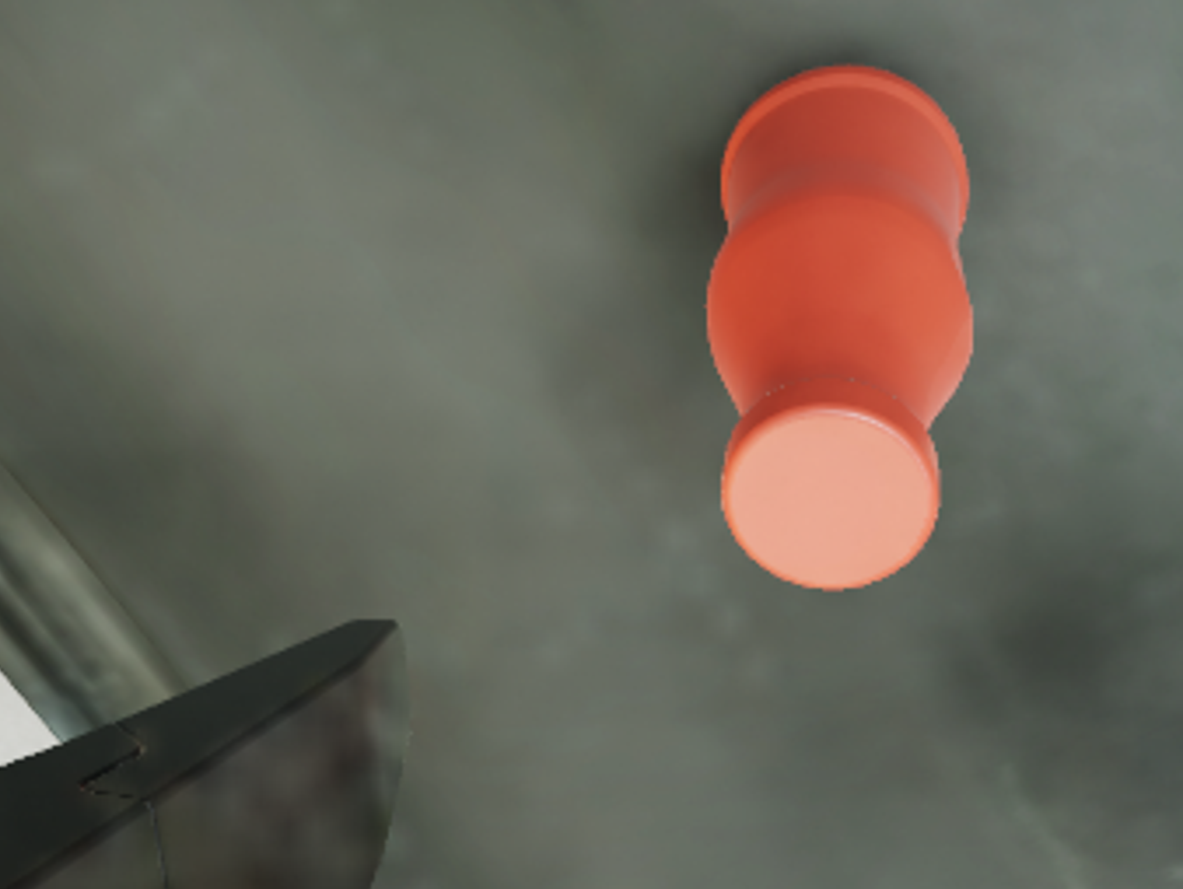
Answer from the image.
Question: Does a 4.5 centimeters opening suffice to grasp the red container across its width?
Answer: yes

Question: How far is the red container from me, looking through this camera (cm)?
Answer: 22.3

